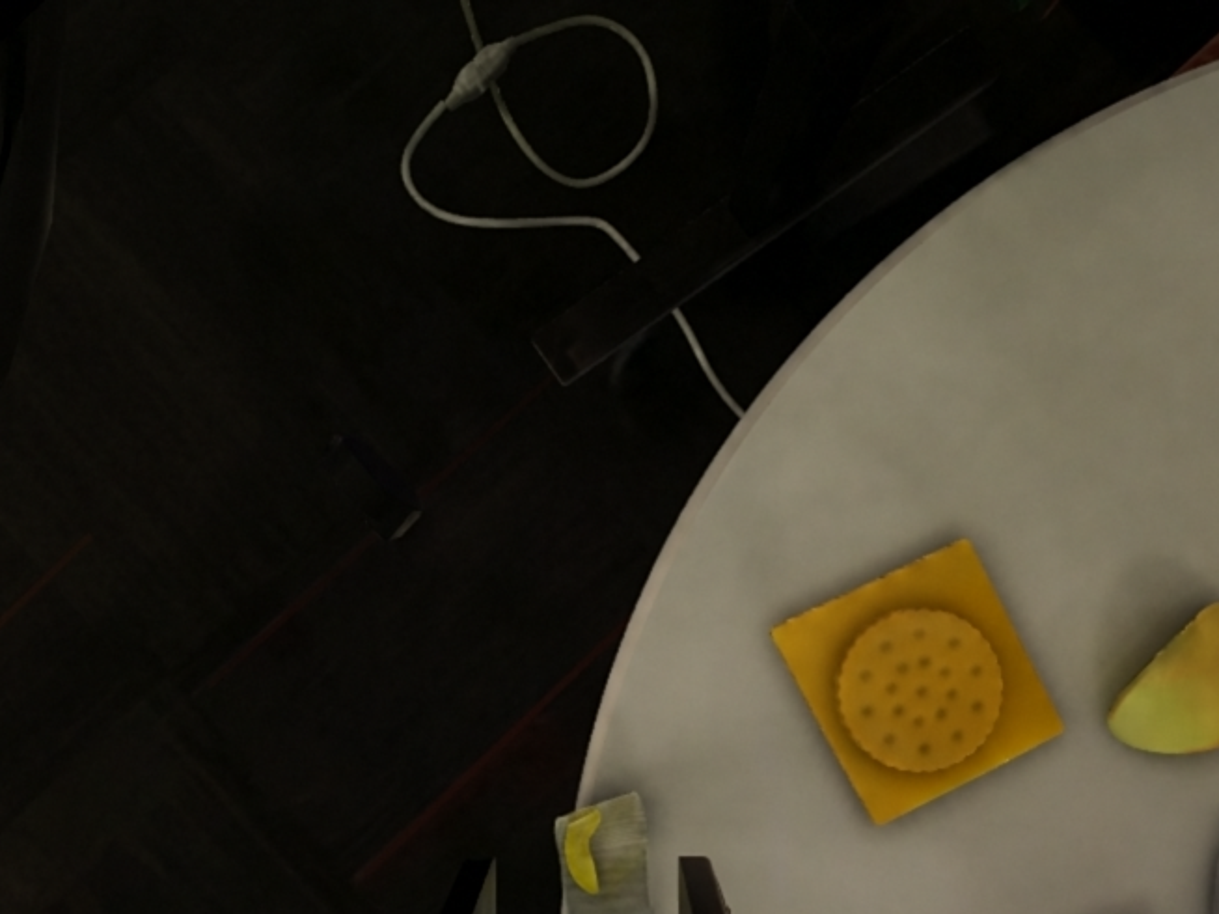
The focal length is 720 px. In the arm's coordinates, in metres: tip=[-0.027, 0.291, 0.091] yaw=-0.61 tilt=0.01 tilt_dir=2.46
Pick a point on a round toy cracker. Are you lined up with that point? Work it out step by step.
Round toy cracker: at (886, 702)
Spot straight below the gripper: (593, 825)
Offset right in the image ≈ 0.084 m
Offset up in the image ≈ 0.034 m
Image right, in the arm's axes = (cos(yaw), sin(yaw)) = (cos(-0.61), sin(-0.61)) = (0.820, -0.573)
Image up, in the arm's axes = (-sin(yaw), cos(yaw)) = (0.573, 0.820)
Move = offset right * image right + offset up * image up = 0.084 * (0.820, -0.573) + 0.034 * (0.573, 0.820) = (0.088, -0.020) m
Goal = tip + move = (-0.027, 0.291) + (0.088, -0.020) = (0.061, 0.271) m
Length of the move = sqrt(0.088^2 + (-0.020)^2) = 0.090 m
Lined up (within 0.02 m)? 0.090 >= 0.02, so no
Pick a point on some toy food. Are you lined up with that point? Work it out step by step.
Toy food: at (1199, 672)
Spot straight below the gripper: (593, 825)
Offset right in the image ≈ 0.171 m
Offset up in the image ≈ 0.044 m
Image right, in the arm's axes = (cos(yaw), sin(yaw)) = (cos(-0.61), sin(-0.61)) = (0.820, -0.573)
Image up, in the arm's axes = (-sin(yaw), cos(yaw)) = (0.573, 0.820)
Move = offset right * image right + offset up * image up = 0.171 * (0.820, -0.573) + 0.044 * (0.573, 0.820) = (0.165, -0.062) m
Goal = tip + move = (-0.027, 0.291) + (0.165, -0.062) = (0.138, 0.229) m
Length of the move = sqrt(0.165^2 + (-0.062)^2) = 0.176 m
Lined up (within 0.02 m)? 0.176 >= 0.02, so no
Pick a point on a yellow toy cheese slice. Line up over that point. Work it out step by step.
Yellow toy cheese slice: at (808, 644)
Spot straight below the gripper: (593, 825)
Offset right in the image ≈ 0.063 m
Offset up in the image ≈ 0.050 m
Image right, in the arm's axes = (cos(yaw), sin(yaw)) = (cos(-0.61), sin(-0.61)) = (0.820, -0.573)
Image up, in the arm's axes = (-sin(yaw), cos(yaw)) = (0.573, 0.820)
Move = offset right * image right + offset up * image up = 0.063 * (0.820, -0.573) + 0.050 * (0.573, 0.820) = (0.080, 0.005) m
Goal = tip + move = (-0.027, 0.291) + (0.080, 0.005) = (0.053, 0.296) m
Length of the move = sqrt(0.080^2 + 0.005^2) = 0.080 m
Lined up already (within 0.02 m)? 0.080 >= 0.02, so no
